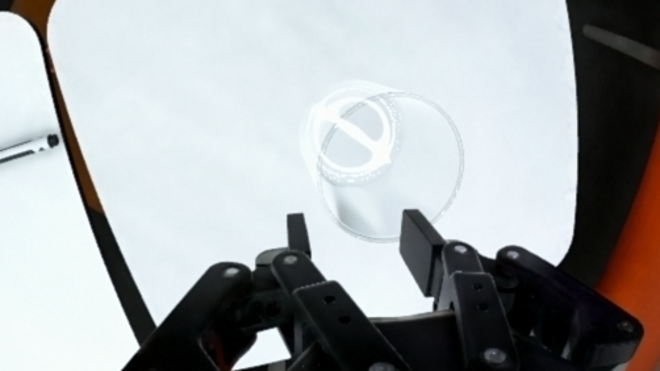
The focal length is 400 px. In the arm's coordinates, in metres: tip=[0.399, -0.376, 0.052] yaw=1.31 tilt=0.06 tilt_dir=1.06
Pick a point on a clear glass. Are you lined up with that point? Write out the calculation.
Clear glass: at (377, 157)
Going straight down, the gripper lands at: (311, 156)
Gap right in the image ≈ 0.050 m
Gap up in the image ≈ -0.003 m
Image right, in the arm's axes = (cos(yaw), sin(yaw)) = (cos(1.31), sin(1.31)) = (0.258, 0.966)
Image up, in the arm's axes = (-sin(yaw), cos(yaw)) = (-0.966, 0.258)
Move = gap right · image right + gap up · image up = 0.050 · (0.258, 0.966) + (-0.003) · (-0.966, 0.258) = (0.016, 0.048) m
New position = tip + move = (0.399, -0.376) + (0.016, 0.048) = (0.415, -0.328) m
Distance to move = √(0.016² + 0.048²) = 0.051 m
Lined up (within 0.02 m)? 0.051 ≥ 0.02, so no
